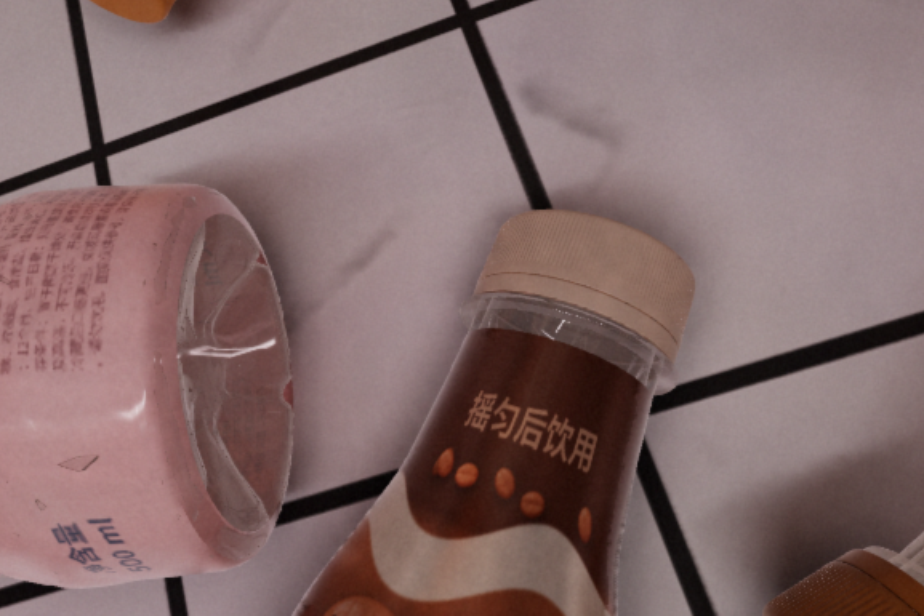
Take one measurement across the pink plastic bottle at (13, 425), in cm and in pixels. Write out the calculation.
True size ≈ 6.1 cm
Opposite edges: (5, 200), (19, 579)
Size in the image = sqrt((19 - 5)^2 + (579 - 200)^2) = 379 px
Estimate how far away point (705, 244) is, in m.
0.154
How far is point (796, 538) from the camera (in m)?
0.135
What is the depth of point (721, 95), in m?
0.162
